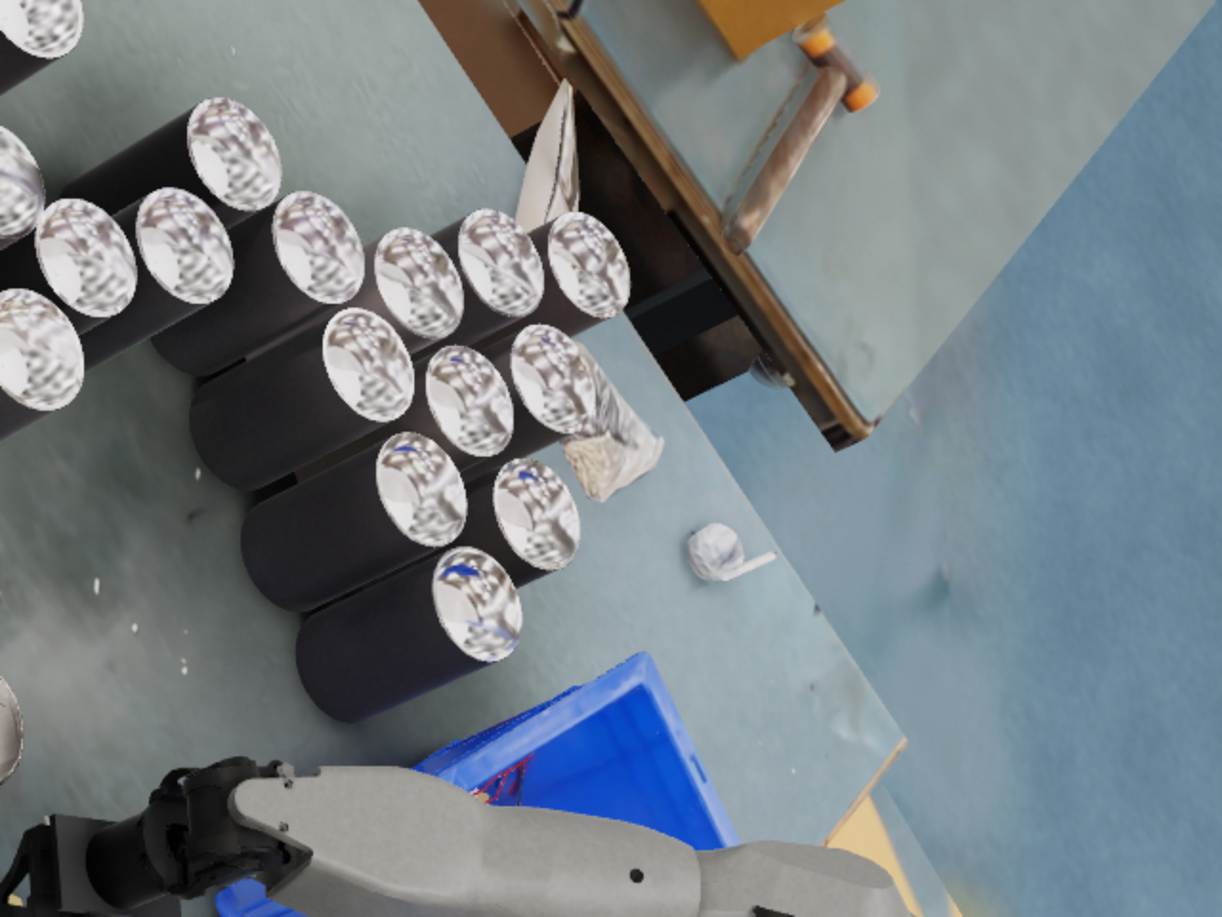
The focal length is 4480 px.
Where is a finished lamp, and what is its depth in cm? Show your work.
Pixel: (400, 501)
Edges: (250, 575), (457, 471)
Size in the image = sqrt((457 - 250)^2 + (575 - 471)^2) = 232 px
Real size: about 17.7 cm
Depth = focal length * real size / size in the image = 4480 * 17.7 / 232 = 341.8 cm
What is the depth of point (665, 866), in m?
2.99
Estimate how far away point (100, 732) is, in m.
3.20
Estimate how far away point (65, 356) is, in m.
3.10
